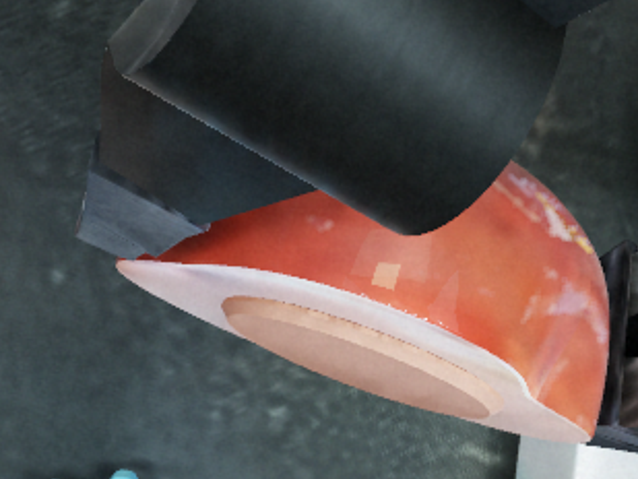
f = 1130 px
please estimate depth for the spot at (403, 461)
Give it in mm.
It's roughly 247 millimeters from the lens.
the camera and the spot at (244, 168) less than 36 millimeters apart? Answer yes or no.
no
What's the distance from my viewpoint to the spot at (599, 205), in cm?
Its depth is about 25.4 centimeters.
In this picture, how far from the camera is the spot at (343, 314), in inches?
About 4.4 inches from the camera.
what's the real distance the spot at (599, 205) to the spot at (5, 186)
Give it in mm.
The distance is about 130 millimeters.
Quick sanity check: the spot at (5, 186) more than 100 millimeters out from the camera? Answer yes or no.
yes
